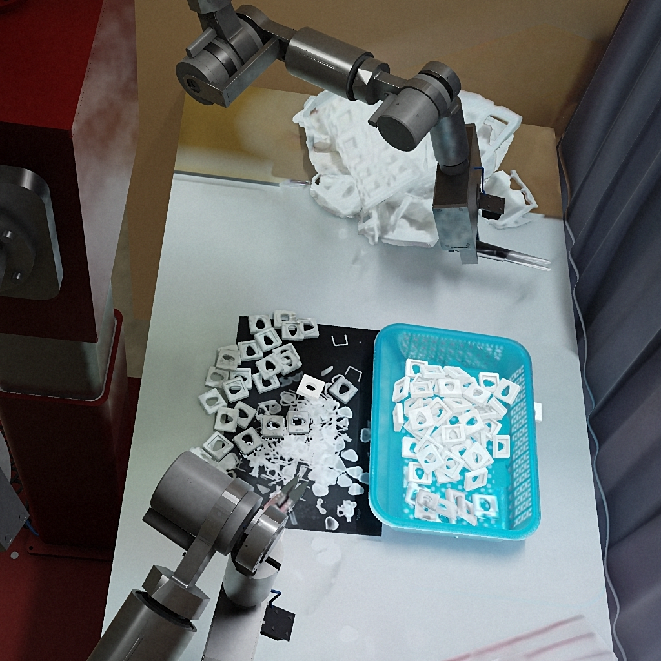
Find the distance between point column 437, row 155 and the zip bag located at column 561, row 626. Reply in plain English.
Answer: It's about 0.59 metres.
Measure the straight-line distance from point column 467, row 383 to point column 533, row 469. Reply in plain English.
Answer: Somewhere around 0.17 metres.
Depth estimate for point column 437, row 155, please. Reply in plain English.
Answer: Somewhere near 1.20 metres.
